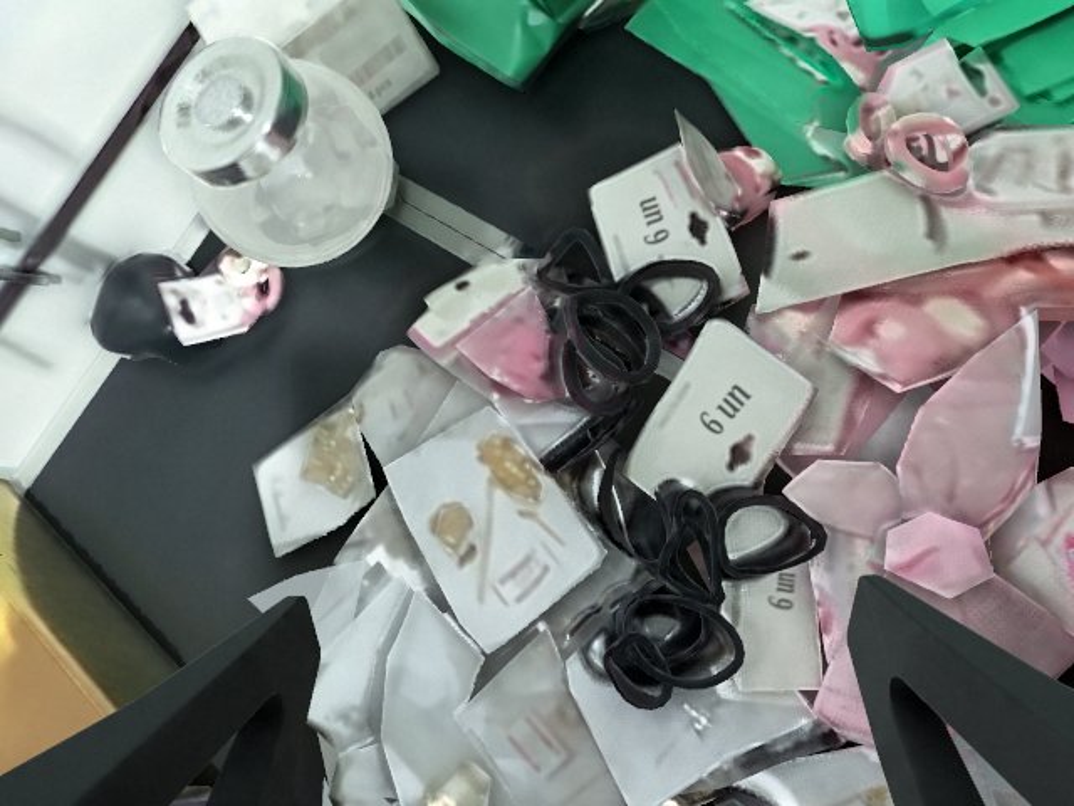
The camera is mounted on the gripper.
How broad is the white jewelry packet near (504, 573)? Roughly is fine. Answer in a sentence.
The white jewelry packet near (504, 573) is approximately 6cm in width.

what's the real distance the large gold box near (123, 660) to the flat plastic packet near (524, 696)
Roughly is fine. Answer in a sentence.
As the crow flies, the large gold box near (123, 660) to the flat plastic packet near (524, 696) is 18cm.

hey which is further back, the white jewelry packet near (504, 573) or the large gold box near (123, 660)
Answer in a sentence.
Comparing the white jewelry packet near (504, 573) with the large gold box near (123, 660), the object at greater depth is the large gold box.

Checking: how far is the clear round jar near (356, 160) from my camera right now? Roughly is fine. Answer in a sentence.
The camera sees the clear round jar near (356, 160) at a depth of 29cm.

